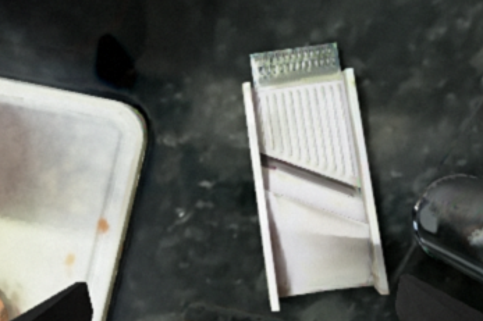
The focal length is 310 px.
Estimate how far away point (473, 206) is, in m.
0.197
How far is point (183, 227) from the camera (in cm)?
25.0
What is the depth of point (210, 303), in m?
0.250
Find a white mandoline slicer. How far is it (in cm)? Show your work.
Position in the image: (301, 179)
Endpoints: (291, 48), (328, 290)
Size in pixels = √((328 − 291)² + (290 − 48)²) = 245 px
Physical size ≈ 19.3 cm
Distance = focal length × physical size ÷ size in pixels = 310 × 19.3 ÷ 245 = 24.4 cm
